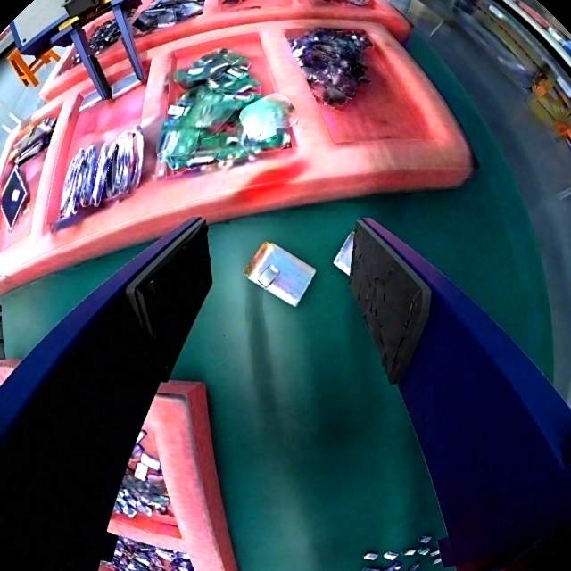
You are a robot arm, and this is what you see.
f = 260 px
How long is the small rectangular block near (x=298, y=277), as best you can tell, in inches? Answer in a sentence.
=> At its longest, the small rectangular block near (x=298, y=277) measures roughly 1.6 inches.
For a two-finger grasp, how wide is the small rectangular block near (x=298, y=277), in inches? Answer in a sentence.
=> The real width of the small rectangular block near (x=298, y=277) is roughly 1.1 inches.
